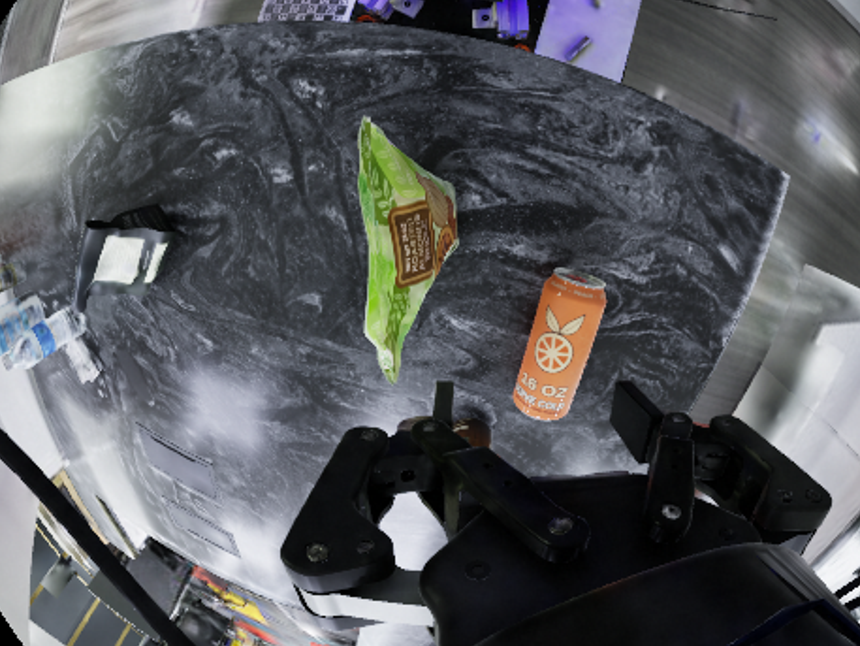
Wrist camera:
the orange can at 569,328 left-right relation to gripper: right
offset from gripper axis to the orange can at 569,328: 67mm to the right, then 19mm down
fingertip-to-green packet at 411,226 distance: 151mm
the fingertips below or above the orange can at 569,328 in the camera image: below
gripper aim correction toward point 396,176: 78mm to the left, then 109mm up
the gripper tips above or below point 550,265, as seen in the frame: below
